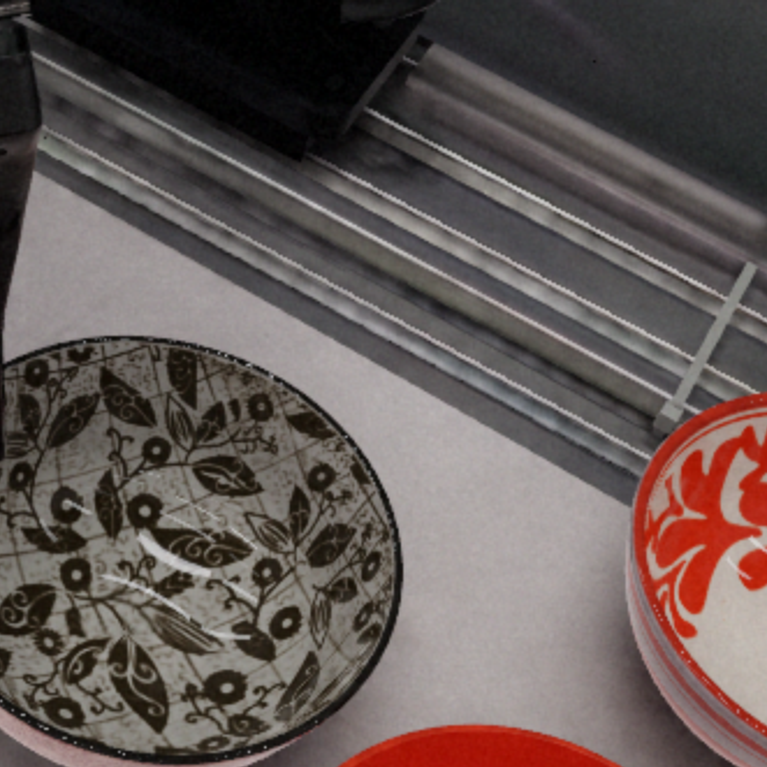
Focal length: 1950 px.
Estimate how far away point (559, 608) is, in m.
0.532
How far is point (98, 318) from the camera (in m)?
0.561
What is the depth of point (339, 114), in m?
0.591
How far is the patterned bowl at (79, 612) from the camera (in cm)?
47.6
